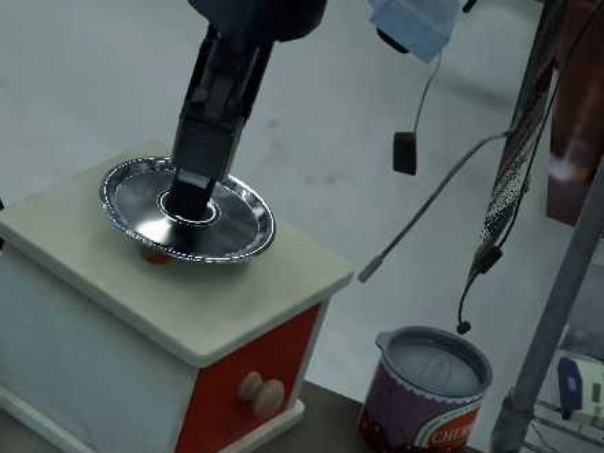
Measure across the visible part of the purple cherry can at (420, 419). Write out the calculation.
Physical span ≈ 6.2 cm
Edge pixels: (365, 400), (467, 436)
Span in pixels = √((467 - 365)² + (436 - 400)²) = 108 px
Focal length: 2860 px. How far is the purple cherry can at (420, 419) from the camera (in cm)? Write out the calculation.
Distance from the camera = focal length × physical span / span in pixels = 2860 × 6.2 / 108 = 164.2 cm
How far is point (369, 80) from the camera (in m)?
3.516
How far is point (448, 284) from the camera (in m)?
3.178
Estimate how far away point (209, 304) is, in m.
1.528
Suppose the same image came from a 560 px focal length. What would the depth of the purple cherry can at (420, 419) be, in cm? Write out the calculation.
Distance from the camera = focal length × physical span / span in pixels = 560 × 6.2 / 108 = 32.1 cm
